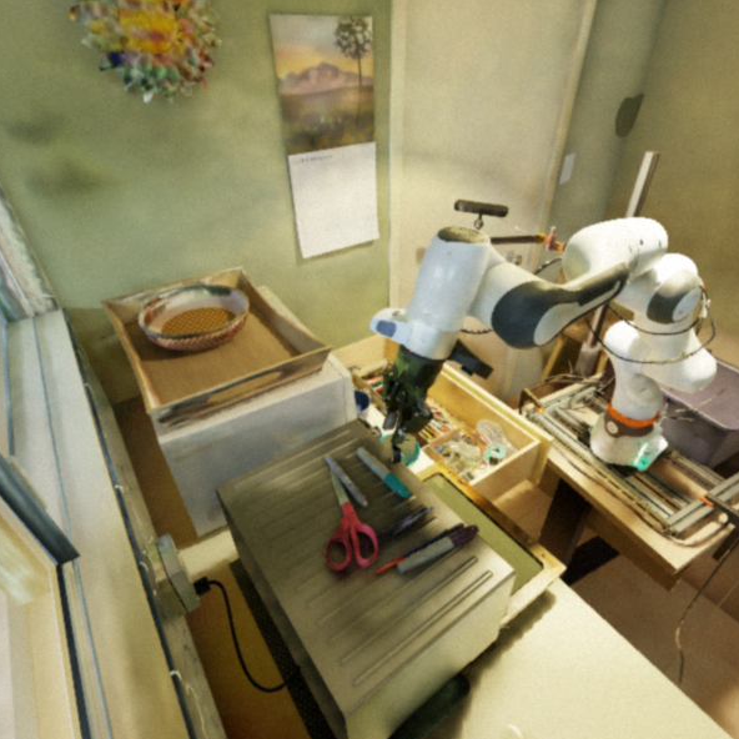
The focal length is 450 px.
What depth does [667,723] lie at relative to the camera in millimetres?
690

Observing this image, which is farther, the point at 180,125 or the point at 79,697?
the point at 180,125

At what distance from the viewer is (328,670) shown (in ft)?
1.76

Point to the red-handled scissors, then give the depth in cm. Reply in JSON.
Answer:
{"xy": [346, 522], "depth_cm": 69.2}

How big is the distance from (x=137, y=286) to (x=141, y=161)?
1.045ft

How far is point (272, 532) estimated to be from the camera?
0.70 meters

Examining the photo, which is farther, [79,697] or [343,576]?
[343,576]

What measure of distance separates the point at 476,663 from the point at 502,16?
1.83 m

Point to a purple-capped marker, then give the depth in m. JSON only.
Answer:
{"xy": [427, 553], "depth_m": 0.643}

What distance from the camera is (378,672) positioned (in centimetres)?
53.6

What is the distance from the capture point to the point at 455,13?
1388mm

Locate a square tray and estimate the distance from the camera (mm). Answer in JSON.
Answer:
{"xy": [196, 390], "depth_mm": 901}

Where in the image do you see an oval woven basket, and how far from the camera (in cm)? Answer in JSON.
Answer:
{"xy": [189, 310], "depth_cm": 115.3}

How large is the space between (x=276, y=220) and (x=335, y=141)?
288 millimetres

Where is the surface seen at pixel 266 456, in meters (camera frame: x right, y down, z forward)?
(-0.217, 0.184, 0.939)

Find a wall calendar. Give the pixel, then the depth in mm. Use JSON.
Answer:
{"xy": [321, 130], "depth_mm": 1301}

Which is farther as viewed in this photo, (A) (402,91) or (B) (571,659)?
(A) (402,91)

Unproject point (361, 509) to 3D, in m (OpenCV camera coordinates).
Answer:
(-0.013, 0.231, 0.727)

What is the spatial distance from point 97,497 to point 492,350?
2.10 metres

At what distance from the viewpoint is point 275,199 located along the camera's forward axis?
1332mm

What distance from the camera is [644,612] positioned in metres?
1.72

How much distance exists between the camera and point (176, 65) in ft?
3.38
